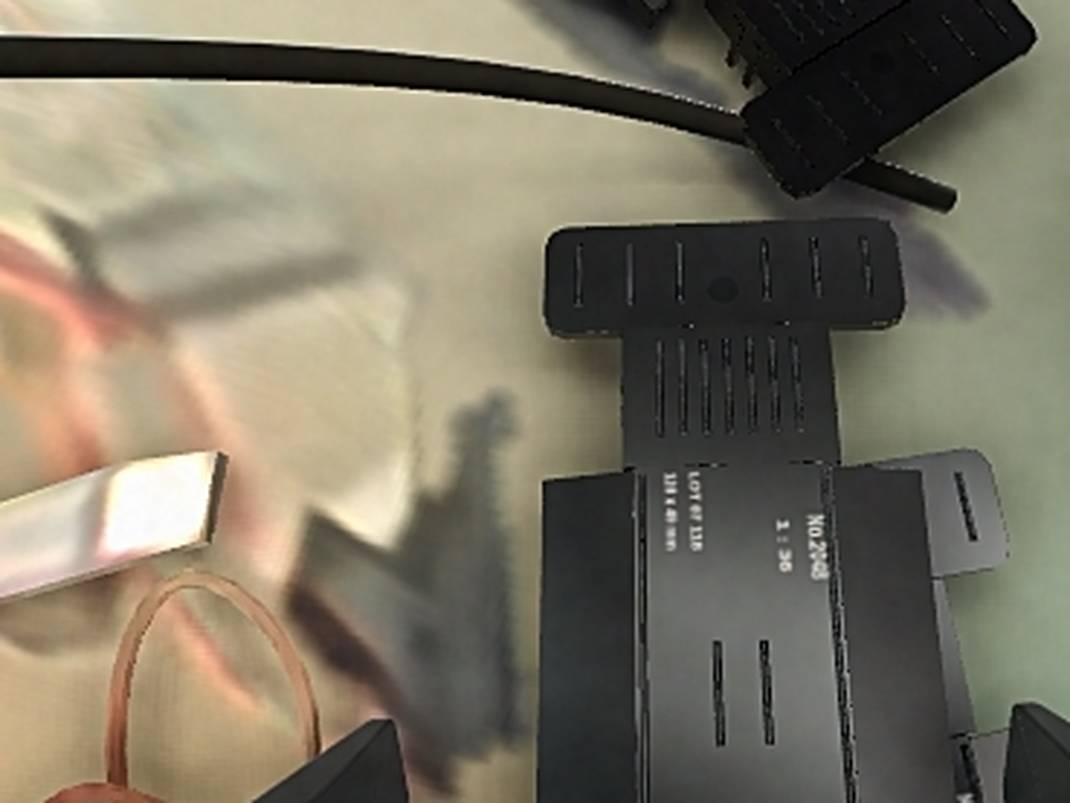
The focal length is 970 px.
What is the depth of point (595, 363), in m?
0.147
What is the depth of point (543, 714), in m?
0.117
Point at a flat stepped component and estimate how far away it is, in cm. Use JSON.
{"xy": [717, 795], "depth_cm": 10.9}
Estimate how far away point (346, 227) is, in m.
0.148
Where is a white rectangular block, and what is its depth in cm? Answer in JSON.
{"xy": [172, 520], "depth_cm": 13.1}
